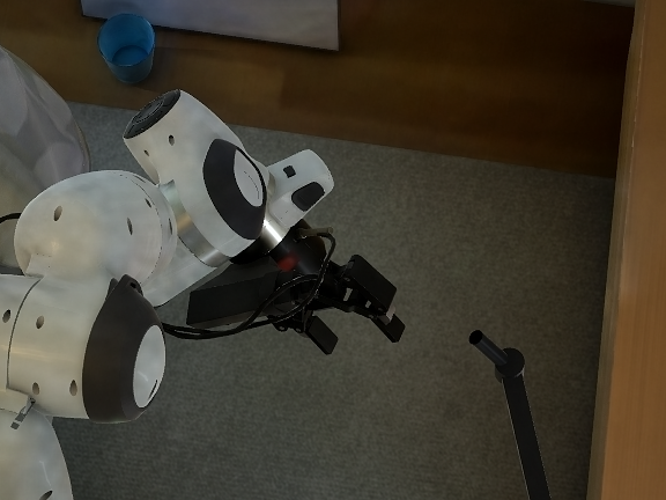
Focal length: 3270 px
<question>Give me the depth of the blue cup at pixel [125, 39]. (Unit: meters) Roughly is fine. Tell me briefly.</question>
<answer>The depth is 4.3m.</answer>
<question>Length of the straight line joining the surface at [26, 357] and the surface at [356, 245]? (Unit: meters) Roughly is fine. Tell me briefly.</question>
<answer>Around 1.6m.</answer>
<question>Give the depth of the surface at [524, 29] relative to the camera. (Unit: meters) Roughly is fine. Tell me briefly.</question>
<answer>Roughly 4.3m.</answer>
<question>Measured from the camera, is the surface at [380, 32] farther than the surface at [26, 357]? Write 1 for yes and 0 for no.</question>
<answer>1</answer>
